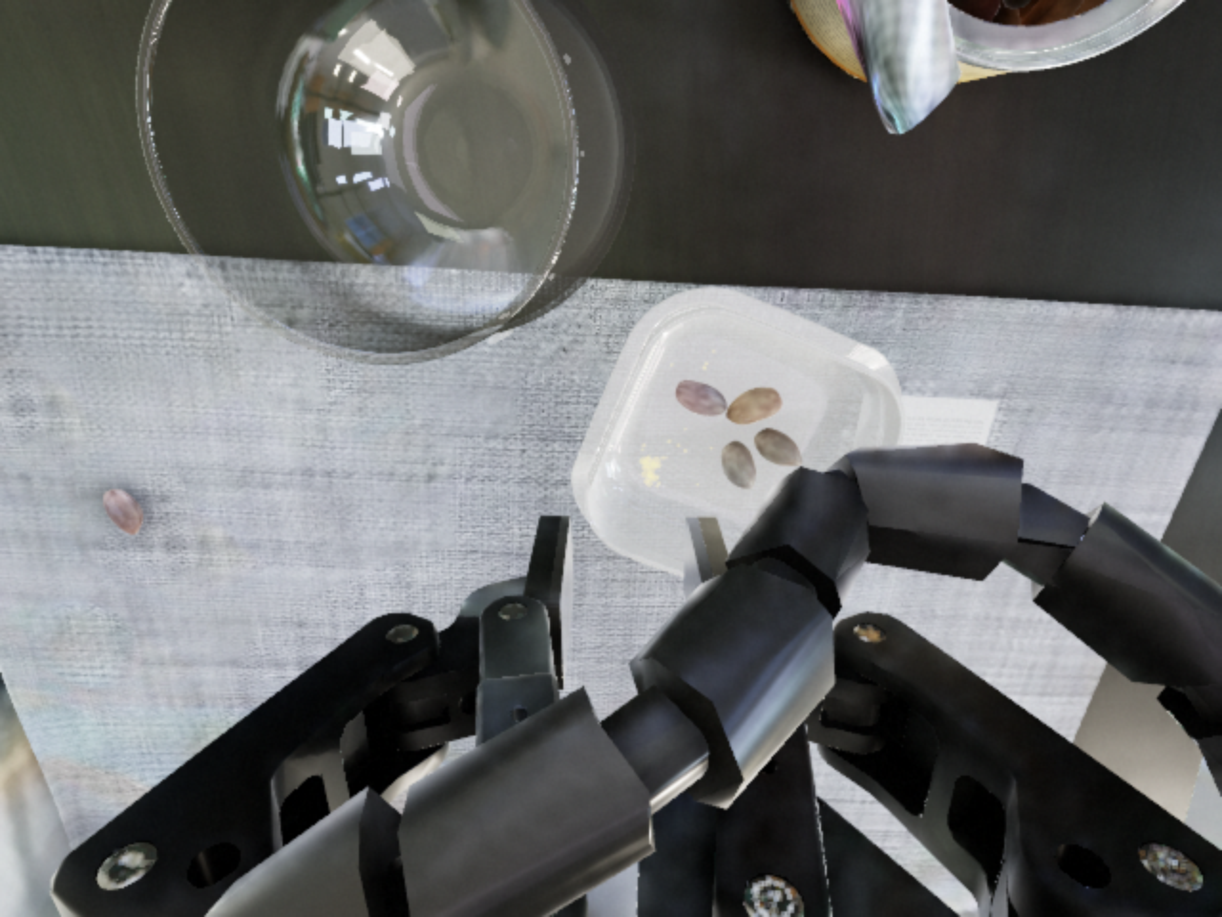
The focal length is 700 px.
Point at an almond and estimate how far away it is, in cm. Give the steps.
Position in the image: (703, 402)
Edge pixels: (676, 390), (727, 407)
Span in pixels = √((727 - 676)² + (407 - 390)²) = 54 px
Actual span ≈ 1.8 cm
Depth = focal length × actual span / span in pixels = 700 × 1.8 / 54 = 23.3 cm
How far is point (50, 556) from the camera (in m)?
0.266
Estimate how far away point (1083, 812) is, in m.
0.086
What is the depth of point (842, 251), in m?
0.222
